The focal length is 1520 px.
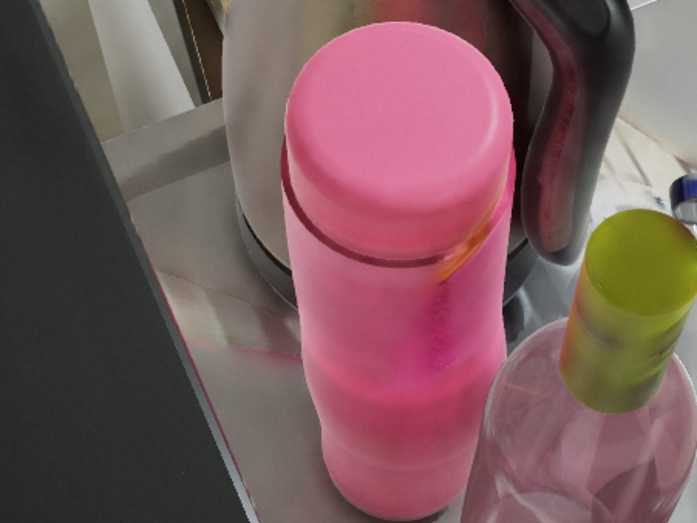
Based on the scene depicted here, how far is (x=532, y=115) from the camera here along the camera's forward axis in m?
0.608

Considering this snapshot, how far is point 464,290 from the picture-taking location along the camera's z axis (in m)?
0.477

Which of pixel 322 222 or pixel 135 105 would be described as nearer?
pixel 322 222

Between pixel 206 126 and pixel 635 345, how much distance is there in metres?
0.402

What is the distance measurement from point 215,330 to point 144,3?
0.326m

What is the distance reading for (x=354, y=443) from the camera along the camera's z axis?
59.2 centimetres

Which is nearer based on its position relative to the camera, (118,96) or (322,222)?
(322,222)

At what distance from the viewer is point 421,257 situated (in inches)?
17.82

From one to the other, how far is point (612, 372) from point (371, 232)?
0.262 ft

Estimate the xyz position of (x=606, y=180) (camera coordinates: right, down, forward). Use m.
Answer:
(0.130, -0.041, 0.765)

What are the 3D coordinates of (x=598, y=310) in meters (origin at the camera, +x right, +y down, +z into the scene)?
(0.067, 0.013, 0.407)

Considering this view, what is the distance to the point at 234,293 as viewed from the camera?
738 millimetres

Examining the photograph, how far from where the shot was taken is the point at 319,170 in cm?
43.4

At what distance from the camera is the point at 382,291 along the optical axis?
0.466 m

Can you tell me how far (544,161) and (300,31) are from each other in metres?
0.112

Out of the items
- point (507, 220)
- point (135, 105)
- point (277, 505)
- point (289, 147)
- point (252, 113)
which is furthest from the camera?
point (135, 105)

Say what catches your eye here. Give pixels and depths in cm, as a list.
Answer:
- pink glass bottle (595,486): 47.8 cm

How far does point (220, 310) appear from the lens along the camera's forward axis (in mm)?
734
